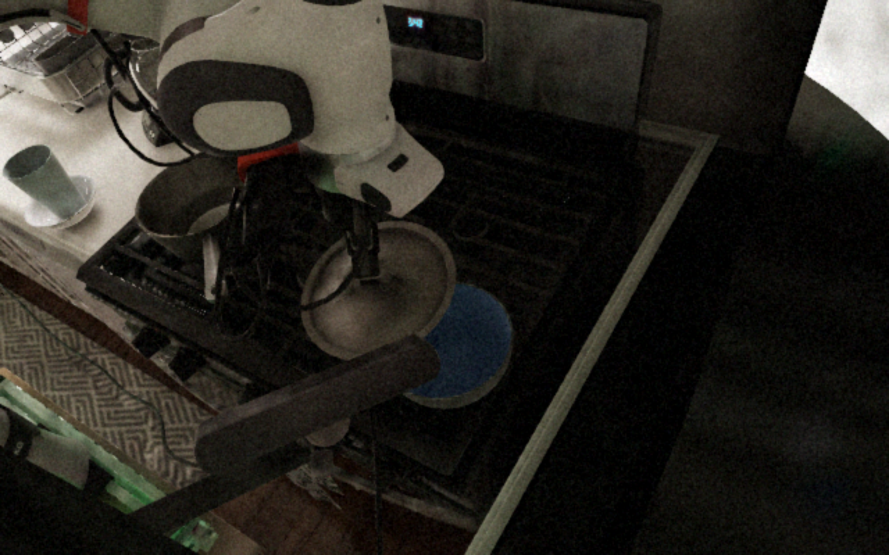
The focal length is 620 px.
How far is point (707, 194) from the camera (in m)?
0.957
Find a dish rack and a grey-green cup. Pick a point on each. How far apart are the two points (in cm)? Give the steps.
Dish rack: at (64, 82), depth ≈ 132.6 cm
Grey-green cup: at (45, 178), depth ≈ 108.5 cm
Offset across the image ≈ 26.9 cm
Depth offset = 132.6 − 108.5 = 24.1 cm
Distance = √(offset across the image² + depth offset²) = √(26.9² + 24.1²) = 36.1 cm
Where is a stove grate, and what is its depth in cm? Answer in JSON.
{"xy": [92, 267], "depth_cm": 104.0}
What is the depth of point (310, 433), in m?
0.420
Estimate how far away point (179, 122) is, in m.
0.450
